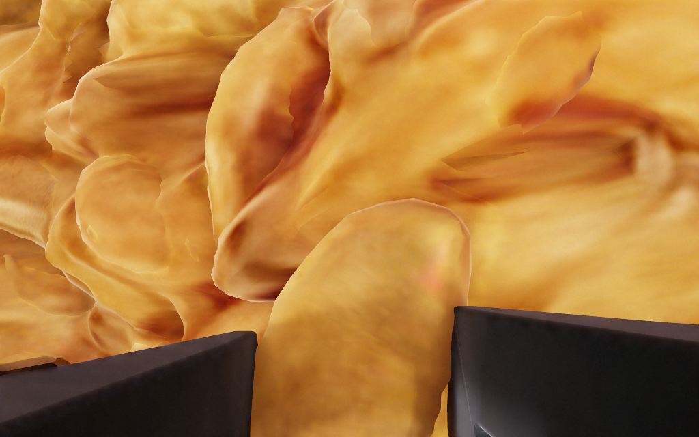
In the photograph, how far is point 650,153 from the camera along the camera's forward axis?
11.1 cm

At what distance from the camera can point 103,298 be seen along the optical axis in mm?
141

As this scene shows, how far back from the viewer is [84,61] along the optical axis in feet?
0.497

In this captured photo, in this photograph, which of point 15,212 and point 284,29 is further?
point 15,212

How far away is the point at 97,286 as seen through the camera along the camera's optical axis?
0.460 ft

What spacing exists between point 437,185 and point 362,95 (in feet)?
0.061

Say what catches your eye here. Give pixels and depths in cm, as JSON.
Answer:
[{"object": "curved yellow-tan food", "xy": [396, 328], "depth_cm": 6.4}]

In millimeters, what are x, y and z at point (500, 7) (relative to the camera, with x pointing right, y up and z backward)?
(21, 29, -90)

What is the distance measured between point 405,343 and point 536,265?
0.038 m

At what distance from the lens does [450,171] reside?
0.093 m

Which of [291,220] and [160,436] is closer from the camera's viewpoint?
[160,436]

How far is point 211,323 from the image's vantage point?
0.131 m

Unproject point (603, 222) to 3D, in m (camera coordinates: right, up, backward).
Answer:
(0.039, -0.001, -0.101)

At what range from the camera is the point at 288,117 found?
0.113 metres

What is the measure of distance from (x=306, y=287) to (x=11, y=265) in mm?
123

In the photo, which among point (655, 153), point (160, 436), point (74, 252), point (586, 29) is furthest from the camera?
point (74, 252)

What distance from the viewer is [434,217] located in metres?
0.070

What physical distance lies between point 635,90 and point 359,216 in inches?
2.14
